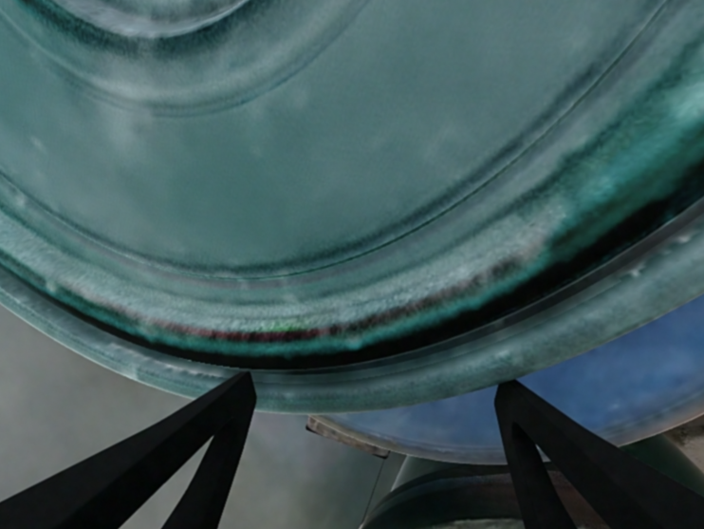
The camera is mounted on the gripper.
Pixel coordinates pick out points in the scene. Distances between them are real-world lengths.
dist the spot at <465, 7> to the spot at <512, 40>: 1.5 cm
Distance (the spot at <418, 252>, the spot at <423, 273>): 0.7 cm
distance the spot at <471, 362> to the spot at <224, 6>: 14.3 cm
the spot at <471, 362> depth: 9.1 cm
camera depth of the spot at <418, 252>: 10.0 cm
